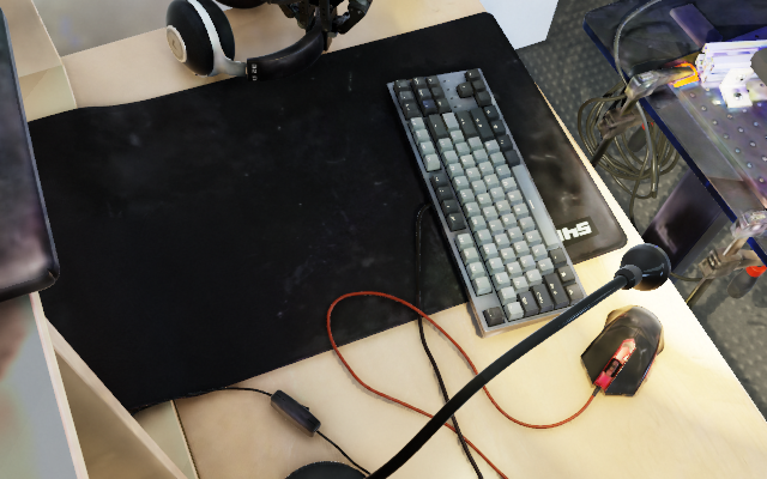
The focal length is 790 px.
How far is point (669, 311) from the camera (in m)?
0.91
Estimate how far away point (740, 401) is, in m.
0.86
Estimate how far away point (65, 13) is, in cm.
139.5
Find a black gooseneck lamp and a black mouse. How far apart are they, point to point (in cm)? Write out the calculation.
Black gooseneck lamp: pixel (646, 259), depth ≈ 50.5 cm
Black mouse: pixel (608, 359), depth ≈ 85.0 cm
Offset across the image ≈ 13.9 cm
Depth offset = 85.0 − 50.5 = 34.5 cm
Straight-line distance = √(offset across the image² + depth offset²) = √(13.9² + 34.5²) = 37.2 cm
